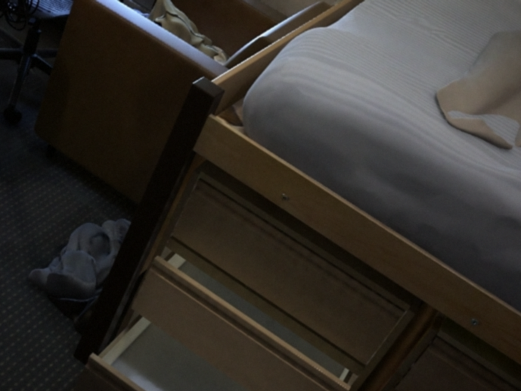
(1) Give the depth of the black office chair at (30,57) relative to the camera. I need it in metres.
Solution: Depth: 3.60 m.
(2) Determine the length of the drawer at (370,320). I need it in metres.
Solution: It comes to about 0.61 m.
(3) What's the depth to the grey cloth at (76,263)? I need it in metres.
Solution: Roughly 2.80 m.
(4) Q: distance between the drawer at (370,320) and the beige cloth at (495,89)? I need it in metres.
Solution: Best guess: 0.64 m.
